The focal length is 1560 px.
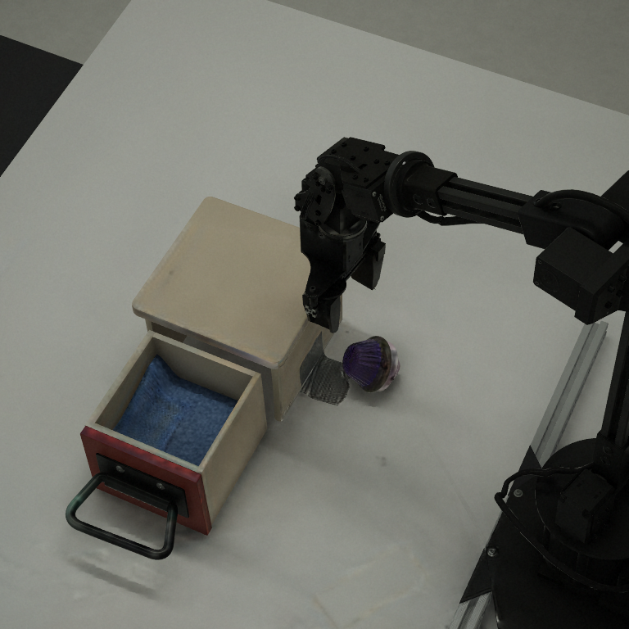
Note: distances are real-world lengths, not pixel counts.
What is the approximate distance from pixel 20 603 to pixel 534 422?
48.5 cm

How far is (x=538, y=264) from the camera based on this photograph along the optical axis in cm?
102.2

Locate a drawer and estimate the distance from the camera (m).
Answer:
(214, 483), 1.339 m

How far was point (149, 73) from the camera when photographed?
5.646ft

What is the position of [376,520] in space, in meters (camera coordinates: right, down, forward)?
(0.054, 0.181, 1.369)

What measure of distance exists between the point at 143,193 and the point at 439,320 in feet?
1.124

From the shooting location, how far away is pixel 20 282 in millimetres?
1545

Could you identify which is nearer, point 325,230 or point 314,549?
point 325,230

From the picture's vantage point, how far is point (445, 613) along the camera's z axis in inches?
51.65

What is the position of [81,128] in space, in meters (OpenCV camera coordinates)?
(-0.250, -0.200, 1.672)

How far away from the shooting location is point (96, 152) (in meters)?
1.649

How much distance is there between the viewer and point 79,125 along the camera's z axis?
5.494 feet

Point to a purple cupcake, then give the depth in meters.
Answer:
(373, 359), 1.420 meters

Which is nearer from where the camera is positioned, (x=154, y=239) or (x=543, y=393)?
(x=543, y=393)

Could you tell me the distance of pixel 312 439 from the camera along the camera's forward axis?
4.666ft

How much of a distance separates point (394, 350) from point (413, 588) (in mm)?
225

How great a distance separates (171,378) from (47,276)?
0.704 ft

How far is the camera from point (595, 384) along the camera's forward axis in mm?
1451

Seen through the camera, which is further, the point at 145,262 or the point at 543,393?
the point at 145,262
